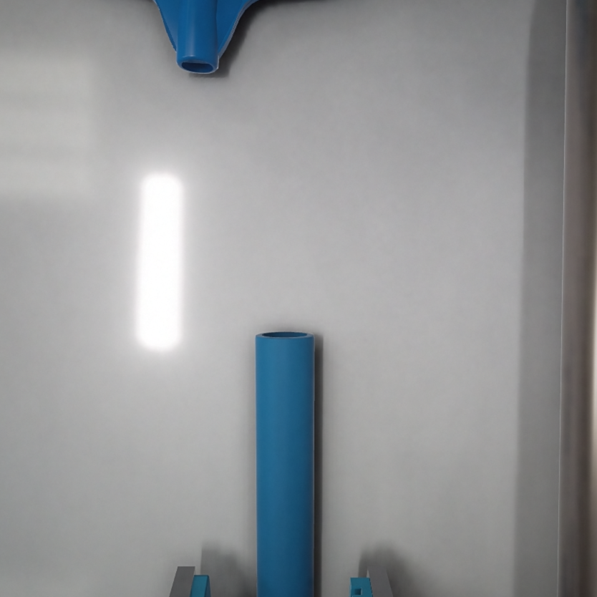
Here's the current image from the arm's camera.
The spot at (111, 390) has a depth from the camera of 113 millimetres.
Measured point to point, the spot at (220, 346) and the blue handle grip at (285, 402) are 22 millimetres apart.
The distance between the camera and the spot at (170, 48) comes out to 111 millimetres.
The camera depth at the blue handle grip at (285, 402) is 101 millimetres.
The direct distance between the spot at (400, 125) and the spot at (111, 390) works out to 85 millimetres.
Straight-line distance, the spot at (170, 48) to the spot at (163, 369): 68 millimetres.
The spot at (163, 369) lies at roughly 114 millimetres from the camera.
